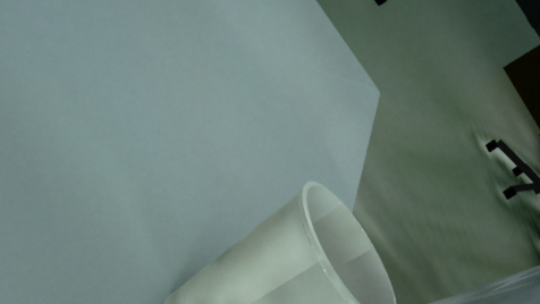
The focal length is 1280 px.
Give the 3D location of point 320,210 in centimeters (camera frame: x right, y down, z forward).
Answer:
(2.2, 2.5, 54.6)

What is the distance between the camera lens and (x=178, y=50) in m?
0.725

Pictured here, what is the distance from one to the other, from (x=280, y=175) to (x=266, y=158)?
0.015 m

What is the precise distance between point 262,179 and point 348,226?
0.592ft

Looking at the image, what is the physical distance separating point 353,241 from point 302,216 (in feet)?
0.195

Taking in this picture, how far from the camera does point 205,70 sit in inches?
29.35

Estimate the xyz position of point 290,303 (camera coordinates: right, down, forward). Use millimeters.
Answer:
(8, 59, 500)

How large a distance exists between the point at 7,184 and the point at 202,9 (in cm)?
33.9

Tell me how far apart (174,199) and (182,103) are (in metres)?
0.090

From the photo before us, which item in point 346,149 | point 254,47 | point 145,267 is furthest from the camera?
point 346,149

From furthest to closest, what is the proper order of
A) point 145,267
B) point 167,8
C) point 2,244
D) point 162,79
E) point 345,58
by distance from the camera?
point 345,58, point 167,8, point 162,79, point 145,267, point 2,244

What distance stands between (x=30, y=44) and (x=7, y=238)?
0.130 m

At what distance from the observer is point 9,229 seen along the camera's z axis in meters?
0.467

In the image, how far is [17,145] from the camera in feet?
1.662

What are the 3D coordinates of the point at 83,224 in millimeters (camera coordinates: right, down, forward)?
(-75, 29, 518)

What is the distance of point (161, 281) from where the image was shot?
0.549 meters

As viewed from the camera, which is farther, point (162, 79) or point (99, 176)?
point (162, 79)

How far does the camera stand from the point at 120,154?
0.584 metres

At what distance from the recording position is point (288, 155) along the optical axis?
79.1 centimetres

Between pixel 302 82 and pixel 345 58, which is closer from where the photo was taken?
pixel 302 82

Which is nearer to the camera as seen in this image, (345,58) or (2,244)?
(2,244)

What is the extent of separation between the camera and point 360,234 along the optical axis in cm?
55.2

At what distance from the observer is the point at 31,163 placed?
508 millimetres
